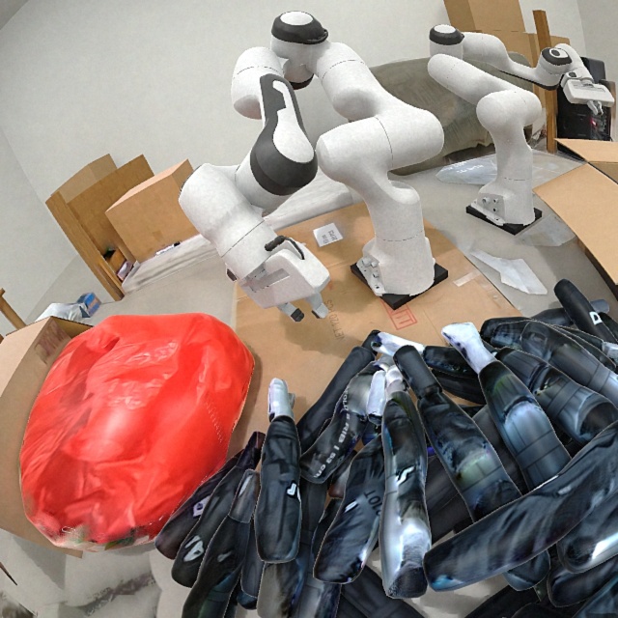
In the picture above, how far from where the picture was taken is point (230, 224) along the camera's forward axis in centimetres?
40.8

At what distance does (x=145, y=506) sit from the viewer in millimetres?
372

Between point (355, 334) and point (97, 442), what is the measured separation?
55.8 cm

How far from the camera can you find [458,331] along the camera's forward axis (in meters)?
0.36

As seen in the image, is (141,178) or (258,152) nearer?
(258,152)

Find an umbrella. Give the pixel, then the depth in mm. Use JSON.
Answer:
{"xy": [204, 591], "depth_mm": 261}

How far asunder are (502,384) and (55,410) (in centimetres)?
71.2

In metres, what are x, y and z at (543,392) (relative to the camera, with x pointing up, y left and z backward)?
(-0.093, -0.261, -0.261)

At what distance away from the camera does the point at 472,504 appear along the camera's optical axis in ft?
0.73

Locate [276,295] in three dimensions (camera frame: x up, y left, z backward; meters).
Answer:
(0.021, 0.051, -0.479)

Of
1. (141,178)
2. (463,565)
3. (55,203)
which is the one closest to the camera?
(463,565)

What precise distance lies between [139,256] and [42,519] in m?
1.27

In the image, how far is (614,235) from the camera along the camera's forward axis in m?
0.34

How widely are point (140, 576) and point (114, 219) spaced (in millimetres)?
1386

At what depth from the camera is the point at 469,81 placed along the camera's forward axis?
1.897ft

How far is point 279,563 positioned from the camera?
27.7 centimetres

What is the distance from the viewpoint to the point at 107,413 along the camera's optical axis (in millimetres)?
411

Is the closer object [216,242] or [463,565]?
[463,565]

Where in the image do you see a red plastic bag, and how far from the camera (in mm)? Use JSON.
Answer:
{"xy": [120, 478], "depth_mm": 371}
